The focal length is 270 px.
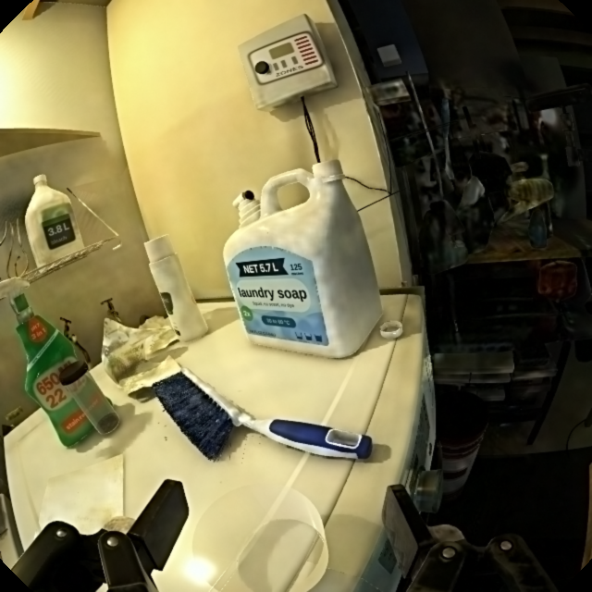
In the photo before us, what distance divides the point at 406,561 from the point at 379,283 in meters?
0.613

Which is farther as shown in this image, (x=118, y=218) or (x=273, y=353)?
(x=118, y=218)

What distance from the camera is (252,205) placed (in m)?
0.426

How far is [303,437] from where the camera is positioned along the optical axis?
223mm

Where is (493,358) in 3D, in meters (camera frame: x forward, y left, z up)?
(0.773, -0.700, -0.221)

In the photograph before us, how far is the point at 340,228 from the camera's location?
333mm

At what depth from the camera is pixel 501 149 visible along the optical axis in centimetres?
95.1

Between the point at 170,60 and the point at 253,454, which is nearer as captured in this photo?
the point at 253,454

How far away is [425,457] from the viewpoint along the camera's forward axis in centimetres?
26.0

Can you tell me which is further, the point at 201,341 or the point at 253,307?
the point at 201,341

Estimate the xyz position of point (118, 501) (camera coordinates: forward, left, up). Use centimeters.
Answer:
(19.0, 19.1, -22.2)

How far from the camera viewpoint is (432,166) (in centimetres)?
73.7

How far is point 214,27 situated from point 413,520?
0.985 metres

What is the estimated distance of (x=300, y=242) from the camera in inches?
12.68

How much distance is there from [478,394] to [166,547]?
1.140m

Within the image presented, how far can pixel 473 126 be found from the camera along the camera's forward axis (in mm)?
611

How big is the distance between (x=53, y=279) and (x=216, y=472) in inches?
33.74
